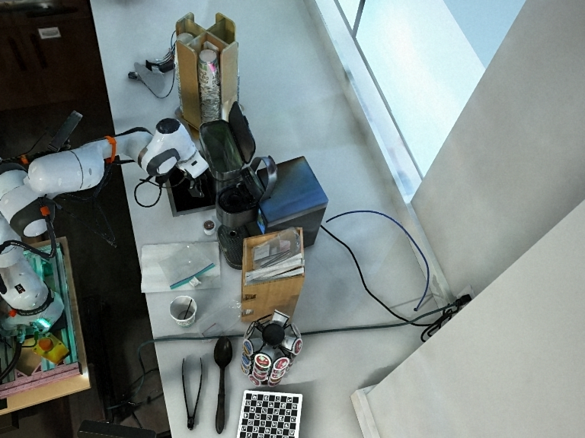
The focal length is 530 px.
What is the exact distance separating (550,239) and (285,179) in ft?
3.795

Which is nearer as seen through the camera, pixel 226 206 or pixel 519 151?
pixel 519 151

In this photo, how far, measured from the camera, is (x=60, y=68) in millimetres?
3044

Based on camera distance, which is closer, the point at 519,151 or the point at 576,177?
the point at 576,177

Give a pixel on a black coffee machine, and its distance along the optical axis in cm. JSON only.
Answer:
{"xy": [275, 192], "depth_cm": 178.0}

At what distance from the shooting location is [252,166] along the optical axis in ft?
5.839

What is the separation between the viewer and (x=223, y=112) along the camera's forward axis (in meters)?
2.162

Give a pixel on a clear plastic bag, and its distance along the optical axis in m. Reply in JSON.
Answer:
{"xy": [215, 329], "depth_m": 1.857}

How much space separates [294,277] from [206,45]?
96.6cm

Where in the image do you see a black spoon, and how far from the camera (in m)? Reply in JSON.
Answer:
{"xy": [221, 347], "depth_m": 1.825}

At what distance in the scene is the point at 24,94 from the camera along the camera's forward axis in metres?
3.131

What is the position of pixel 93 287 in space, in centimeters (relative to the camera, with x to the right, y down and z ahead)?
(-104.0, 36.0, 279.1)

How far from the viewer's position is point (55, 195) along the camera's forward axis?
4.598ft

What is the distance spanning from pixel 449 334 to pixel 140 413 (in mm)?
1907

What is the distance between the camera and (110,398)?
8.079 ft

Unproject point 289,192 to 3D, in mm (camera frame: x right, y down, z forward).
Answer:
(-11, -88, 1786)

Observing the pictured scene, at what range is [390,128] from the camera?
225.9 cm

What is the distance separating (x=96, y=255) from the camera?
9.454ft

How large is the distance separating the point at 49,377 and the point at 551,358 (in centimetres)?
160.9

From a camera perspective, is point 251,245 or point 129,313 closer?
point 251,245
